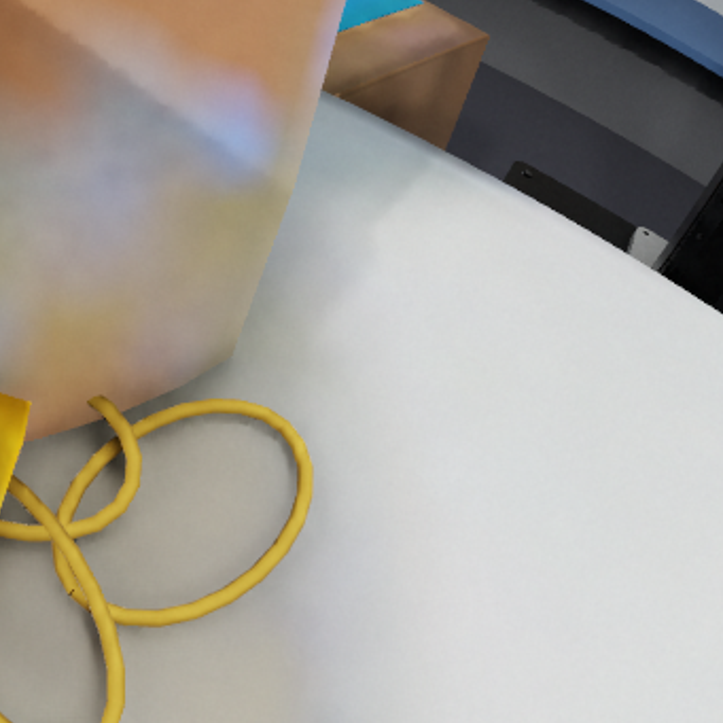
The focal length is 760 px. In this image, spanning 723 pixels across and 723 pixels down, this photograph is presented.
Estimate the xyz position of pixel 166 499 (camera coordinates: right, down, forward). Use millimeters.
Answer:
(-21, 15, 80)

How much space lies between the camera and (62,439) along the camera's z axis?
0.08m

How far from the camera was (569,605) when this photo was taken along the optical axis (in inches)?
3.37

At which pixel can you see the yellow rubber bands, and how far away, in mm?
[90, 596], 68 mm

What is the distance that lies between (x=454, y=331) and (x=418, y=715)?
0.173 ft

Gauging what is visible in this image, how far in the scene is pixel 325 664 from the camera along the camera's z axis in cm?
7.4

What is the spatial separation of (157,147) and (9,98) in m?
0.01

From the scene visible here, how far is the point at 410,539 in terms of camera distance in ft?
0.28

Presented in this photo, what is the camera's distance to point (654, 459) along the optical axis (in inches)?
4.03

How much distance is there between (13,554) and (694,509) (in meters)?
0.09

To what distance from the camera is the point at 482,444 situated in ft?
0.32

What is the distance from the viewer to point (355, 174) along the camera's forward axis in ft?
0.40

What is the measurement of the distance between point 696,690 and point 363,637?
4.4 centimetres

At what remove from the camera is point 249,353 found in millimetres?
95

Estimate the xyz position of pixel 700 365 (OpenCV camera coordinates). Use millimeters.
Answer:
(56, 1, 117)
